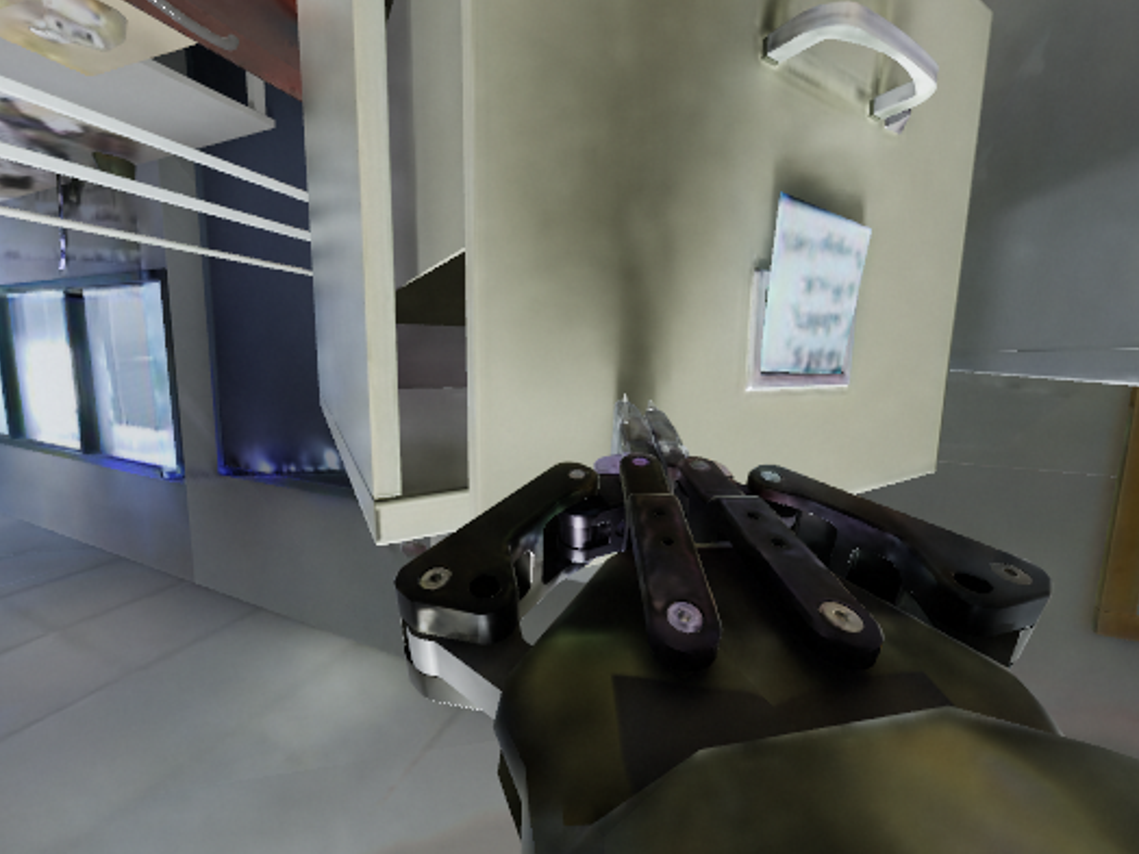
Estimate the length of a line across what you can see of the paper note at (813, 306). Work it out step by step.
Actual size ≈ 7.8 cm
Endpoints: (806, 373), (825, 209)
Apparent size = √((825 − 806)² + (373 − 209)²) = 165 px
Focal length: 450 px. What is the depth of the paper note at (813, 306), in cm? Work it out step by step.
Depth = focal length × actual size / apparent size = 450 × 7.8 / 165 = 21.3 cm
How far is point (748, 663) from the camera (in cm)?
7.1
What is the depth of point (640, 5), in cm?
15.5
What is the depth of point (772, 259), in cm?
19.8
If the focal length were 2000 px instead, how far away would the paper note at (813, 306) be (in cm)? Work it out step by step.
Depth = focal length × actual size / apparent size = 2000 × 7.8 / 165 = 94.5 cm
